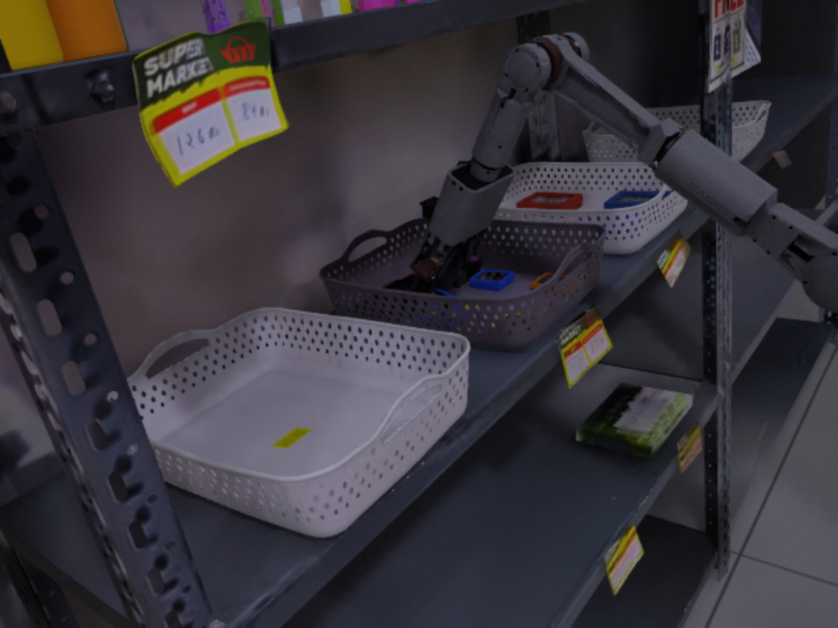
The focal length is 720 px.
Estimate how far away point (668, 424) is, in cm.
128.2
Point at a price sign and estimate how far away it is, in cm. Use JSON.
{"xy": [588, 340], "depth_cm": 89.7}
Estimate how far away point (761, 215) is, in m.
0.637
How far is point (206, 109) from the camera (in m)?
0.441
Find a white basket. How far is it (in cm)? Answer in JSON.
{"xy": [297, 445], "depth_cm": 72.8}
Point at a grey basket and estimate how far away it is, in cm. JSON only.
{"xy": [528, 266], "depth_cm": 104.9}
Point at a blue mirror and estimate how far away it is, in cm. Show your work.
Pixel: (499, 278)
Edges: (471, 278), (511, 278)
Apparent span = 511 − 471 = 40 px
True span ≈ 5.9 cm
Depth = focal length × true span / apparent span = 720 × 5.9 / 40 = 106.2 cm
